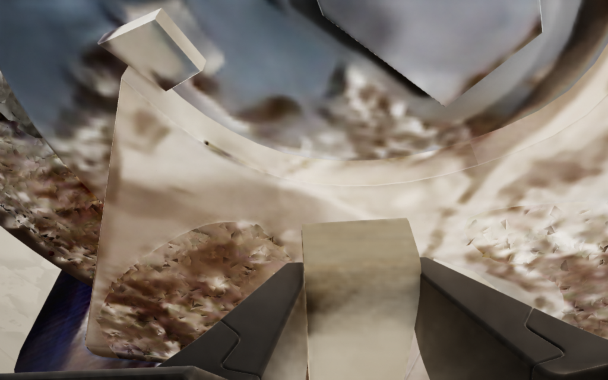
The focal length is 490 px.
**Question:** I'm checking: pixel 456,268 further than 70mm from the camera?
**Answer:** Yes.

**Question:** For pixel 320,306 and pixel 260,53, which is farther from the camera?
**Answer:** Pixel 260,53, by depth.

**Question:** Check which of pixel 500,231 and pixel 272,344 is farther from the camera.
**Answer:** That would be pixel 500,231.

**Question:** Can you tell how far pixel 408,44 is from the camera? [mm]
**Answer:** About 113mm.

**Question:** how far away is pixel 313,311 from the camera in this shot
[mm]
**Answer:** Estimated at 98mm.

